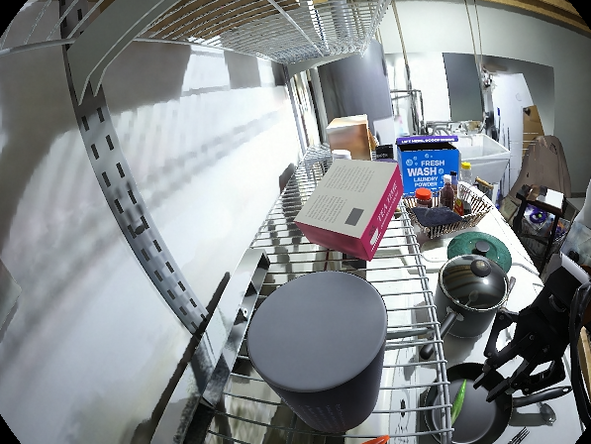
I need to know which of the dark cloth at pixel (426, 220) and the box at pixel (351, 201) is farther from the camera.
dark cloth
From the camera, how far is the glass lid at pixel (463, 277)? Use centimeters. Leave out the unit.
44.9
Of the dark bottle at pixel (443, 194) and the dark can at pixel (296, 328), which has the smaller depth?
dark can
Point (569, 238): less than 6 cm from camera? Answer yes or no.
no
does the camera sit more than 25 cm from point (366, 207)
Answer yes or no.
yes
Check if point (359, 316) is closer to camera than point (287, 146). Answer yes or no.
yes
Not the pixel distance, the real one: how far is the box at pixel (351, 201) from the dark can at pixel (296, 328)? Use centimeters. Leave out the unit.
25.2
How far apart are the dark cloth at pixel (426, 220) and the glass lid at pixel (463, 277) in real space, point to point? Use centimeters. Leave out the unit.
31.0
